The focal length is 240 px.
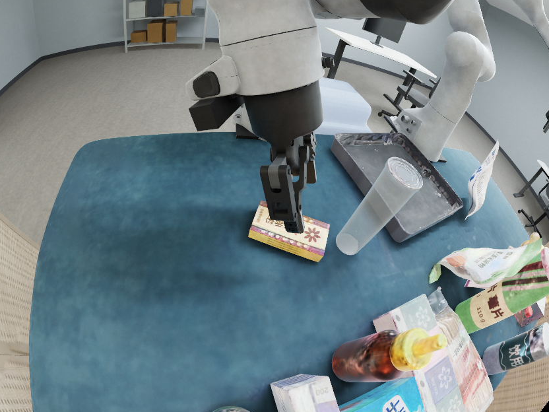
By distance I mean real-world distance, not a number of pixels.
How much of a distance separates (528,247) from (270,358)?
1.513ft

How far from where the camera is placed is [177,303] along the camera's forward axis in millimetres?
269

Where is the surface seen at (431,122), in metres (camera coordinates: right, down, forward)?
(0.454, -0.232, 0.559)

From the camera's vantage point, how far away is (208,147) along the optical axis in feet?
1.48

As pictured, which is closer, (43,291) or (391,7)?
(391,7)

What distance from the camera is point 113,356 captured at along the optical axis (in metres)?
0.20

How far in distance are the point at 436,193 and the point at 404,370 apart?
50.3 cm

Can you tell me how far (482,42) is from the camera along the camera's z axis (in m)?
0.37

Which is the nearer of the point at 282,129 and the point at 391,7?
the point at 391,7

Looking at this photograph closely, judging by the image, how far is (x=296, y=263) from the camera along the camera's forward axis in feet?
1.12

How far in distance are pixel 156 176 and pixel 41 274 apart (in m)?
0.26

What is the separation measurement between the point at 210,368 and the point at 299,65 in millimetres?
318

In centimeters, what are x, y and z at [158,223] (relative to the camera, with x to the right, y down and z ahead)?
(-17.2, 2.8, 33.0)

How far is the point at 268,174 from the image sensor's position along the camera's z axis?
0.669 feet

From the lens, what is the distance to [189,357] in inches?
9.13

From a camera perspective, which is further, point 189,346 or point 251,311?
point 251,311

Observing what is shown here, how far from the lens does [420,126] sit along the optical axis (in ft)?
1.91
